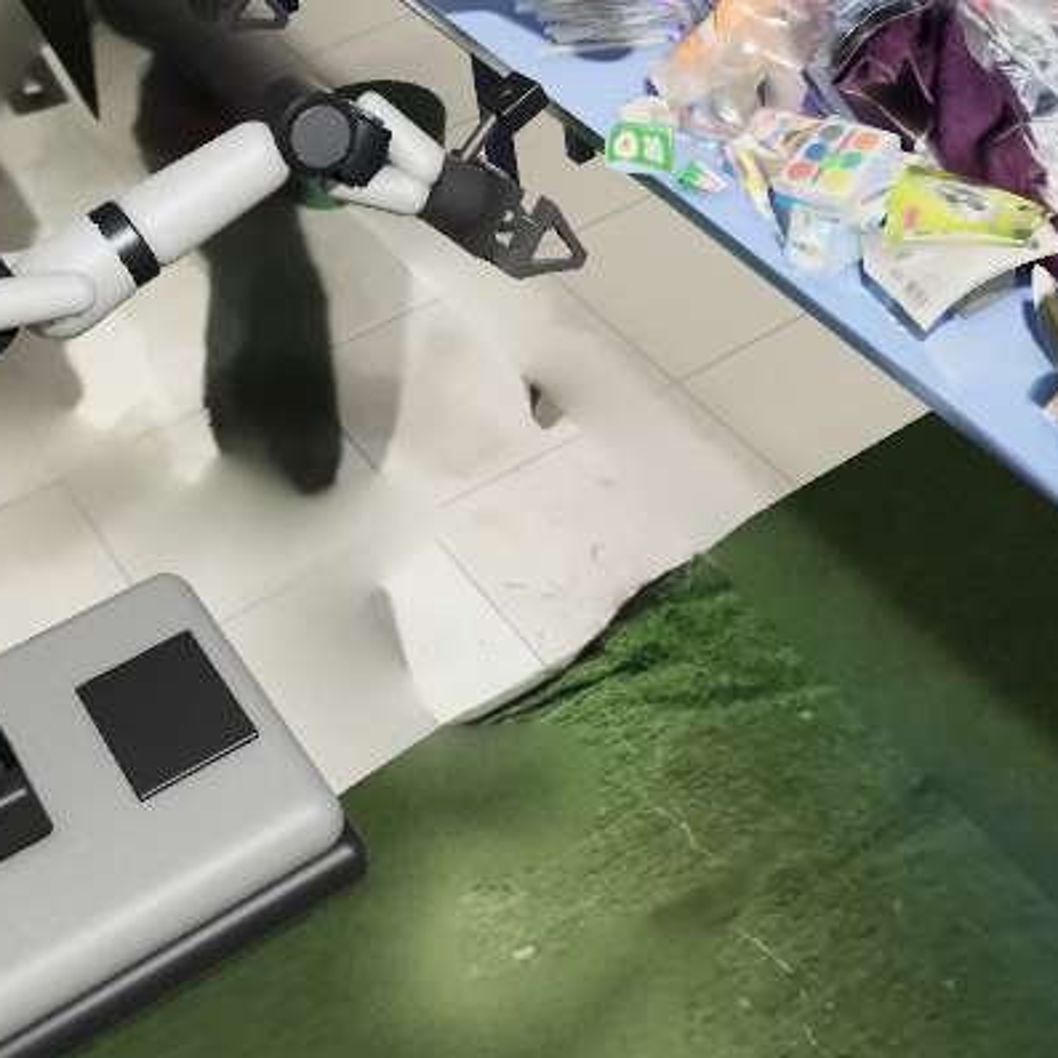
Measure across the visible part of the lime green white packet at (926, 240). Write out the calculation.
Actual span ≈ 13.2 cm
Edges: (869, 273), (1010, 193)
Span in pixels = √((1010 − 869)² + (273 − 193)²) = 162 px
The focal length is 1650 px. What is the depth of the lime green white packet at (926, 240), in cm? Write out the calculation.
Depth = focal length × actual span / span in pixels = 1650 × 13.2 / 162 = 134.4 cm
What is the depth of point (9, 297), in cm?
113.3
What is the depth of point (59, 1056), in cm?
176.7
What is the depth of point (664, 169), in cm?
158.4
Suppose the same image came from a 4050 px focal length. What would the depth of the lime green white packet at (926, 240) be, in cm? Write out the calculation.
Depth = focal length × actual span / span in pixels = 4050 × 13.2 / 162 = 330.0 cm
